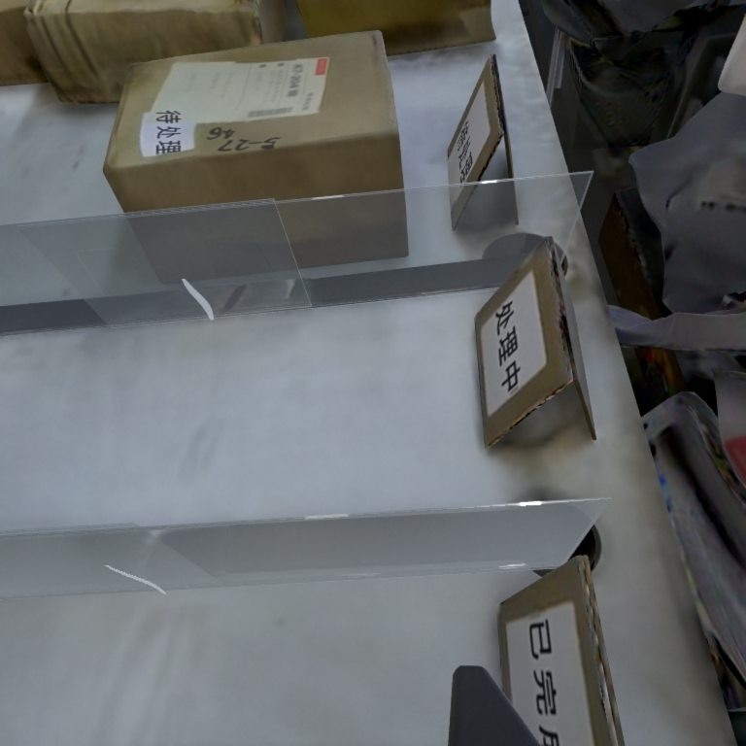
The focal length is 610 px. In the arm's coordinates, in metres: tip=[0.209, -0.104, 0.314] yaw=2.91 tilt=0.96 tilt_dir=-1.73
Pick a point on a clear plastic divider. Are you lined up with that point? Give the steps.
Clear plastic divider: pixel (27, 573)
Going straight down, the gripper lands: below the picture
Offset right in the picture ≈ -0.214 m
Offset up in the picture ≈ 0.076 m
Picture right, in the arm's axes = (cos(yaw), sin(yaw)) = (cos(2.91), sin(2.91)) = (-0.973, 0.230)
Picture up, in the arm's axes = (-sin(yaw), cos(yaw)) = (-0.230, -0.973)
Move = offset right × picture right + offset up × picture up = -0.214 × (-0.973, 0.230) + 0.076 × (-0.230, -0.973) = (0.191, -0.123) m
Goal = tip + move = (0.209, -0.104) + (0.191, -0.123) = (0.400, -0.227) m
Length of the move = √(0.191² + (-0.123)²) = 0.227 m
Lined up (within 0.02 m)? 0.227 ≥ 0.02, so no
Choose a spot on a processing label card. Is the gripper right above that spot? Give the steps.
Processing label card: pixel (517, 330)
Going straight down, the gripper lands: below the picture
Offset right in the picture ≈ 0.055 m
Offset up in the picture ≈ 0.225 m
Picture right, in the arm's axes = (cos(yaw), sin(yaw)) = (cos(2.91), sin(2.91)) = (-0.973, 0.230)
Picture up, in the arm's axes = (-sin(yaw), cos(yaw)) = (-0.230, -0.973)
Move = offset right × picture right + offset up × picture up = 0.055 × (-0.973, 0.230) + 0.225 × (-0.230, -0.973) = (-0.105, -0.206) m
Goal = tip + move = (0.209, -0.104) + (-0.105, -0.206) = (0.104, -0.310) m
Length of the move = √((-0.105)² + (-0.206)²) = 0.231 m
Lined up (within 0.02 m)? 0.231 ≥ 0.02, so no
